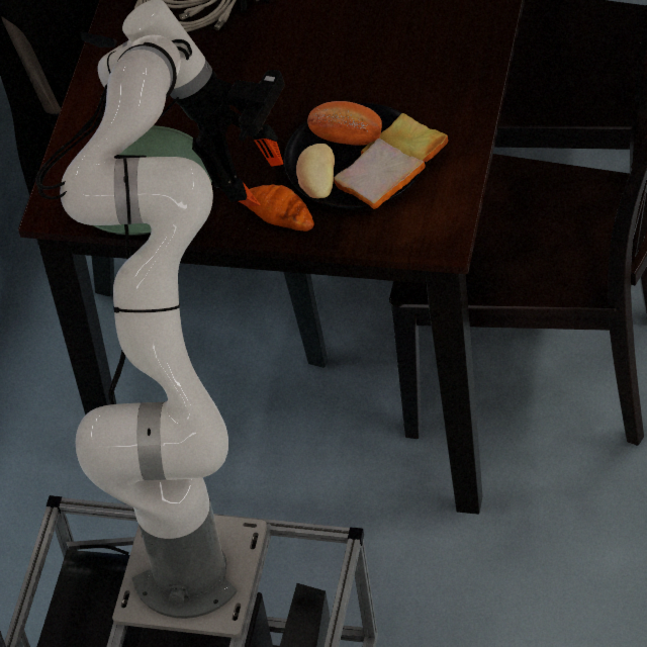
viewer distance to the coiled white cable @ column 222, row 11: 483 cm
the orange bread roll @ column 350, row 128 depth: 453 cm
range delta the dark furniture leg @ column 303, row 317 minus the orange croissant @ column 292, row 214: 69 cm
